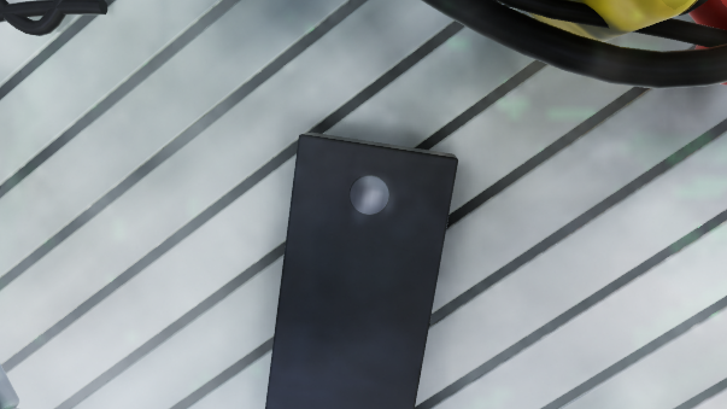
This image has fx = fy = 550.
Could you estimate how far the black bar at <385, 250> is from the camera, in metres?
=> 0.200 meters
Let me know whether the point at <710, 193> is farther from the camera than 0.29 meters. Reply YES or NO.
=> NO
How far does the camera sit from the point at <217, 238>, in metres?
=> 0.230 meters
